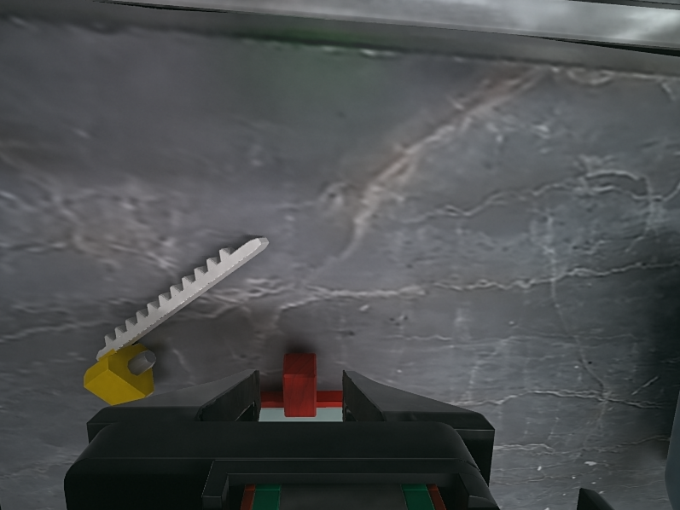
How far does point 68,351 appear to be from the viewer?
169 mm

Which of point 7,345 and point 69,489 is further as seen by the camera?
point 7,345

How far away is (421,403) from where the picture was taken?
9.3 cm

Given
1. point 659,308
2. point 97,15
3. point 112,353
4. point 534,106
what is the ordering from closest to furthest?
point 97,15
point 534,106
point 112,353
point 659,308

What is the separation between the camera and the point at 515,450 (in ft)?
0.73

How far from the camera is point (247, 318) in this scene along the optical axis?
6.58 inches

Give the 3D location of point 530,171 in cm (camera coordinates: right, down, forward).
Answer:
(6.4, -2.8, 14.5)

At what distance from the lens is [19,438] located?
19.4 cm

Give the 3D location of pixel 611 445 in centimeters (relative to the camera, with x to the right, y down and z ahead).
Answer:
(14.1, 10.0, 22.4)

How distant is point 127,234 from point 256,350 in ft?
0.23

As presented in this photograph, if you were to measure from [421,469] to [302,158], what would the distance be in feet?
0.33

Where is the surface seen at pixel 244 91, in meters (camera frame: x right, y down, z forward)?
(-0.030, -0.050, 0.125)

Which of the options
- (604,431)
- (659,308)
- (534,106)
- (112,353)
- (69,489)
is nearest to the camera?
(69,489)

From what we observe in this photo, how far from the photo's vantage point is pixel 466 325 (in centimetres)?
17.7

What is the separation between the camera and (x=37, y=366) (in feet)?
0.56

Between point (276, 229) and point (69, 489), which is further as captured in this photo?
point (276, 229)

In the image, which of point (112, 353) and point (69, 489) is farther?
point (112, 353)

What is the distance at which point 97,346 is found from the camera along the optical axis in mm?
169

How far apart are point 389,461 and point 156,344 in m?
0.14

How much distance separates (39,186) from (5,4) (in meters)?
0.05

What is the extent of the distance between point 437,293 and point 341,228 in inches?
1.94

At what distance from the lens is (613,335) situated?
7.29 inches

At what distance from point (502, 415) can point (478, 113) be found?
0.488 ft
